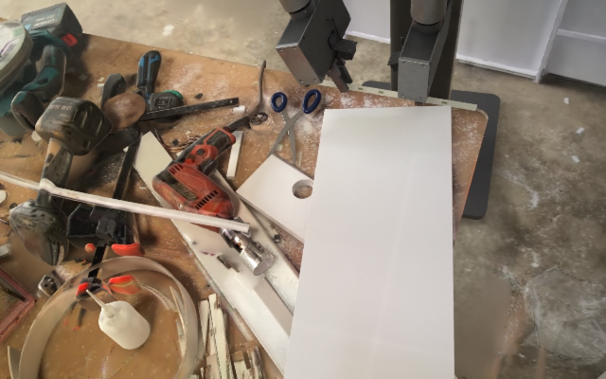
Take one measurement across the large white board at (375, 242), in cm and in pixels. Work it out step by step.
Actual span ≈ 19.7 cm
Opposite edges: (304, 242), (452, 242)
Span in the image = 452 - 304 = 148 px
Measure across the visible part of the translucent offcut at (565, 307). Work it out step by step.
Actual span ≈ 24.3 cm
Opposite edges: (565, 272), (565, 359)
Span in the image = 359 - 272 = 87 px
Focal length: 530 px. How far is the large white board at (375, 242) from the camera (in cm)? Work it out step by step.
Distance = focal length * actual span / span in the image = 530 * 19.7 / 148 = 70.5 cm
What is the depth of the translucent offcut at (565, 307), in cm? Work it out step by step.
Distance = focal length * actual span / span in the image = 530 * 24.3 / 87 = 148.0 cm
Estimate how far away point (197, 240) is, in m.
0.82
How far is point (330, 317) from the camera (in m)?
0.67
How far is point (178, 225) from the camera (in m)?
0.84
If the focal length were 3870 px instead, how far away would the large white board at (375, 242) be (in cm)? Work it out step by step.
Distance = focal length * actual span / span in the image = 3870 * 19.7 / 148 = 515.1 cm
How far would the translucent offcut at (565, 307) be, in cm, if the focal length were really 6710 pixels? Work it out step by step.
Distance = focal length * actual span / span in the image = 6710 * 24.3 / 87 = 1874.2 cm
